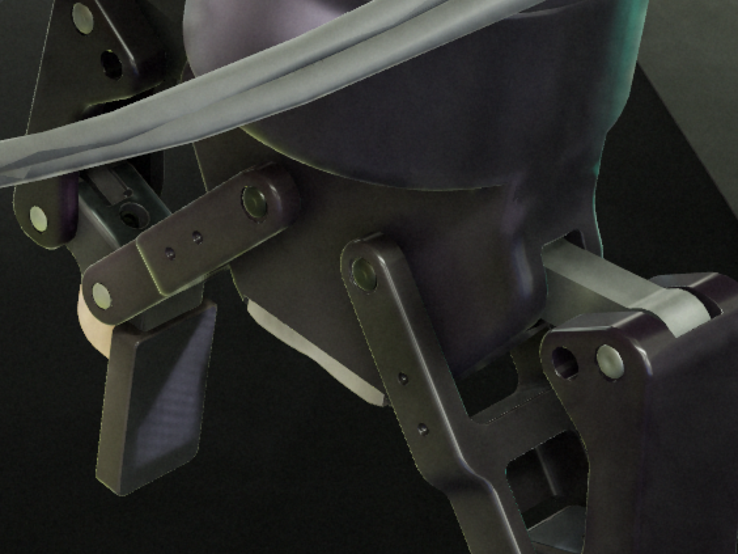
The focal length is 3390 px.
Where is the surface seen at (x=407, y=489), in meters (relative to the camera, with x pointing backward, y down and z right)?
(-1.018, 0.064, 0.012)

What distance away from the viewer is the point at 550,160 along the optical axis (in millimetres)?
537

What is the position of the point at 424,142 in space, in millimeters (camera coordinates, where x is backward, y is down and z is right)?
(-526, -21, 9)

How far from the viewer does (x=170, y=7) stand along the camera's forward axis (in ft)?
1.952

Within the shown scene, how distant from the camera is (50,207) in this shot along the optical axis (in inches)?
24.44

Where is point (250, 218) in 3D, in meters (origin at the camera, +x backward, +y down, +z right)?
(-0.575, -0.010, -0.020)

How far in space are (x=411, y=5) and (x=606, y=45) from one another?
0.318ft

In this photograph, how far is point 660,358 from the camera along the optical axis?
1.731 ft

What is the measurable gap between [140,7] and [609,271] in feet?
0.342

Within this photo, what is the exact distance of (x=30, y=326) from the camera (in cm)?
105.8

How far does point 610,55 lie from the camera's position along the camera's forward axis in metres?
0.535

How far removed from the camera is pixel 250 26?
1.731 ft

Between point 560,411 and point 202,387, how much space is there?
0.096 metres

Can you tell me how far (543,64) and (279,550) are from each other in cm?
47.8

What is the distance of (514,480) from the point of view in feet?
1.895

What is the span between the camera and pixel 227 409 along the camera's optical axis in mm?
1038
